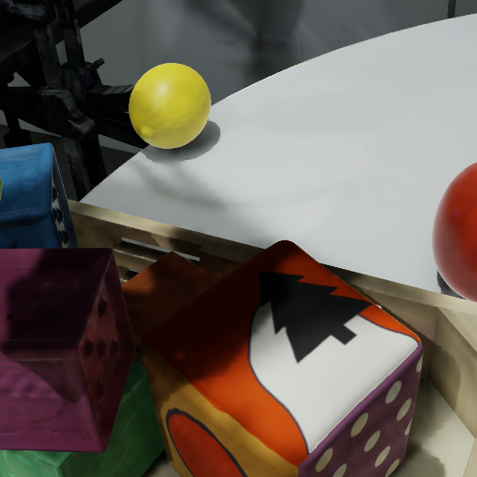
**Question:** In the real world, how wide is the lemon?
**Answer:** 0.059 meters

